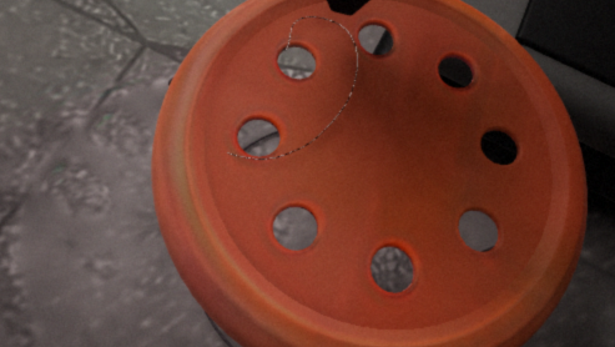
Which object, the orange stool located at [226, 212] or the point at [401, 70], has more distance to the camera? point at [401, 70]
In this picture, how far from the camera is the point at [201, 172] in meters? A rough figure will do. 0.25
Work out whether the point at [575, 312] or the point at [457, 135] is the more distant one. point at [575, 312]
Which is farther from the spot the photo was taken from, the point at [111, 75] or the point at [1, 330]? point at [111, 75]
